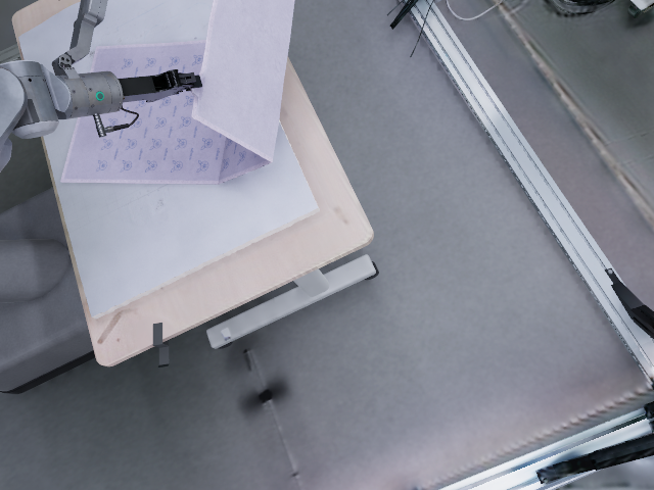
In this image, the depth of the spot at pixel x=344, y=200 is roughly 1.15 m.
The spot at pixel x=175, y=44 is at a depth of 1.34 m.
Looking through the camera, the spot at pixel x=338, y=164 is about 1.18 m away.
